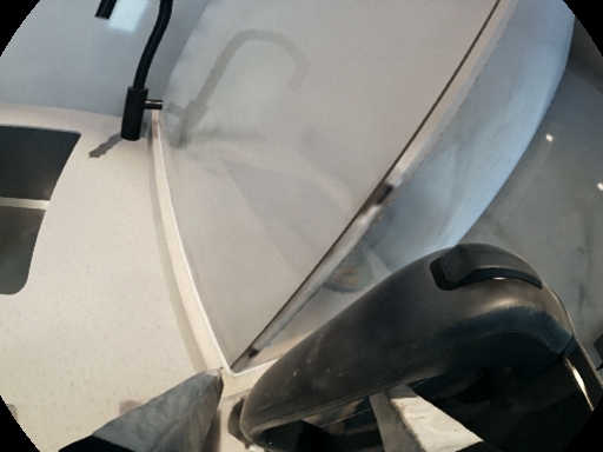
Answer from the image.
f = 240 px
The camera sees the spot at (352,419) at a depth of 3.6 inches.
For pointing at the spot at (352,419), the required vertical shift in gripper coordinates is down.
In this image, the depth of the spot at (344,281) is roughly 4.7 inches.
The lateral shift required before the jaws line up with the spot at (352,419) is 1.2 inches to the right.
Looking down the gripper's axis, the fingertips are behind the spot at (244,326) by 2.6 inches.
